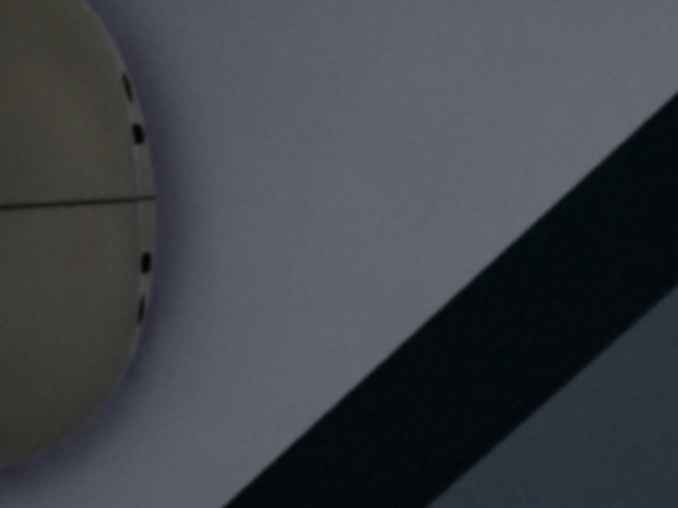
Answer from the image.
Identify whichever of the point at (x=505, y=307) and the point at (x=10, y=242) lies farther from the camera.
point at (x=505, y=307)
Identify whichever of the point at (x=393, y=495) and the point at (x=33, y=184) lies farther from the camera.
point at (x=393, y=495)
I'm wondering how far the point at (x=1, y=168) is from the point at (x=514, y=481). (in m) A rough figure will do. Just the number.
0.09
